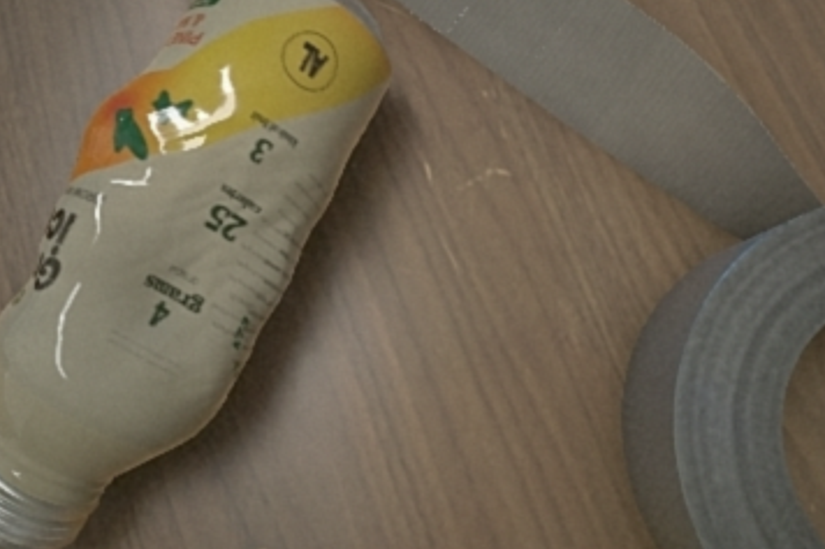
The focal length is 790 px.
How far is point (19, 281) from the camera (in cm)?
26.6
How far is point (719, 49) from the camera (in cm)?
29.0
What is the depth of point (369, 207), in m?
0.273
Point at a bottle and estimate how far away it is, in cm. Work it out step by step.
Location: (184, 306)
Edges: (56, 208), (268, 316)
Size in the image = sqrt((268 - 56)^2 + (316 - 208)^2) = 238 px
Real size: about 6.4 cm
Distance = focal length * real size / size in the image = 790 * 6.4 / 238 = 21.2 cm
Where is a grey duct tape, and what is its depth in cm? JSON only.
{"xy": [738, 325], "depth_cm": 21.2}
